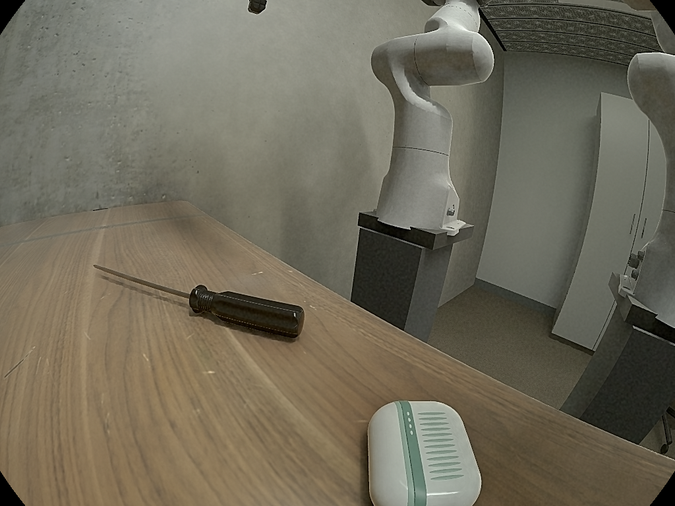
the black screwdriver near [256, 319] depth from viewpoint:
0.175 metres
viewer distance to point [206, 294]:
0.187 metres
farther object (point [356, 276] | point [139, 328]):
Point [356, 276]
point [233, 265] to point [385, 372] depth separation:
0.134 metres
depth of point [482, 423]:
0.115 metres
